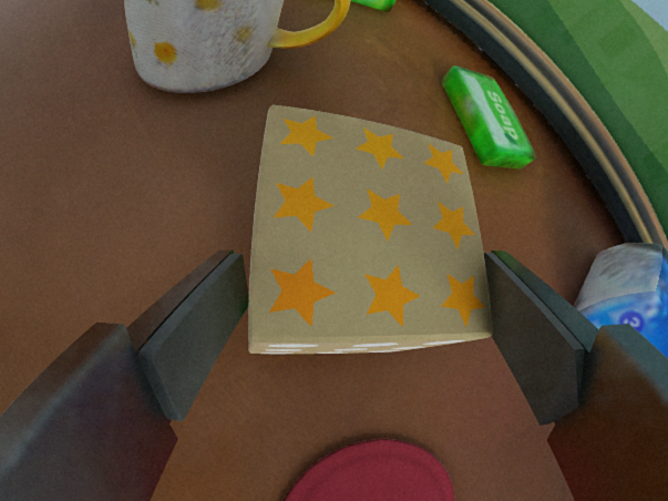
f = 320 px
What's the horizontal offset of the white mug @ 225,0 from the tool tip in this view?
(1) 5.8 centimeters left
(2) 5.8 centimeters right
(1)
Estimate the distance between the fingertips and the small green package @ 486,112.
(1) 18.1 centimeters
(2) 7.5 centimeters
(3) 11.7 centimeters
(1)
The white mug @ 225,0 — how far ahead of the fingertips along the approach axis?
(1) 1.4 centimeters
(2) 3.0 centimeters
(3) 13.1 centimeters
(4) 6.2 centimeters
(4)
